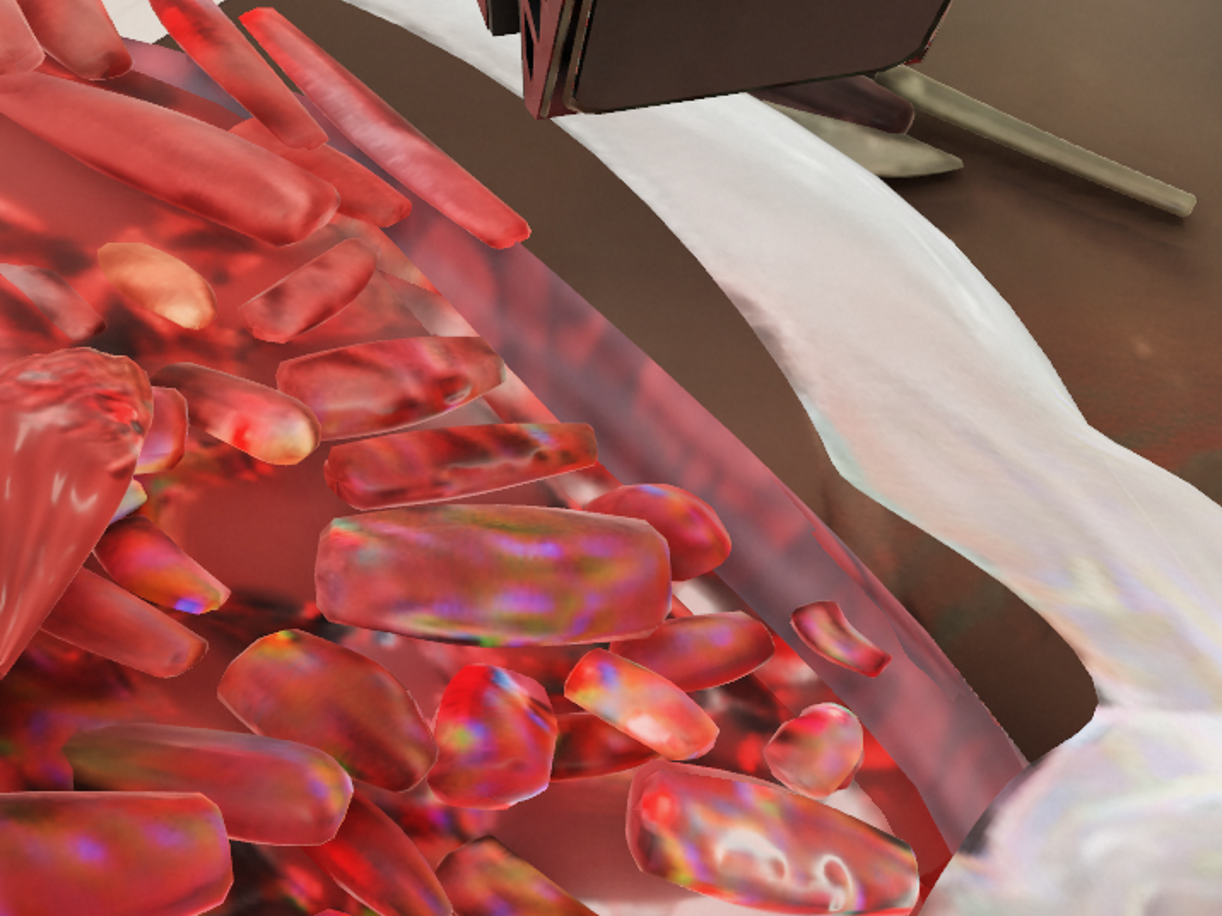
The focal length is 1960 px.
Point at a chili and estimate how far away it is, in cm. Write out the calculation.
Pixel: (807, 875)
Opposite edges: (627, 807), (919, 891)
Size in pixels = √((919 − 627)² + (891 − 807)²) = 304 px
Real size ≈ 3.6 cm
Distance from the camera = focal length × real size ÷ size in pixels = 1960 × 3.6 ÷ 304 = 23.2 cm
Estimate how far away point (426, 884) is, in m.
0.213
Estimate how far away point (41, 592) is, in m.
0.217
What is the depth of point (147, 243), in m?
0.293
